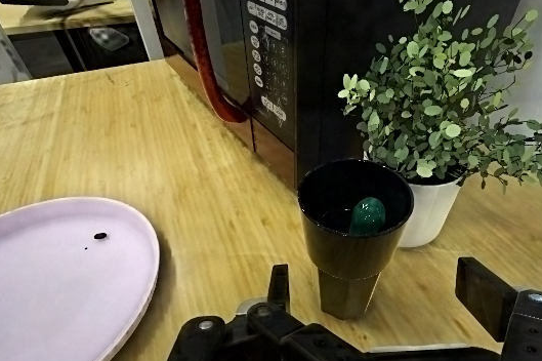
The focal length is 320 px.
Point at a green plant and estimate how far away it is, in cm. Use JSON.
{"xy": [426, 171], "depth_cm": 22.3}
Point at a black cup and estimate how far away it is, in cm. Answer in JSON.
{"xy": [344, 288], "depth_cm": 24.2}
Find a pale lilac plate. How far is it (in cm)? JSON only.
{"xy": [35, 311], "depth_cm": 29.5}
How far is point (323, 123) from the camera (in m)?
0.329
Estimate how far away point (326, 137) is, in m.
0.345
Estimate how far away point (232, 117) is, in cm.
40.6
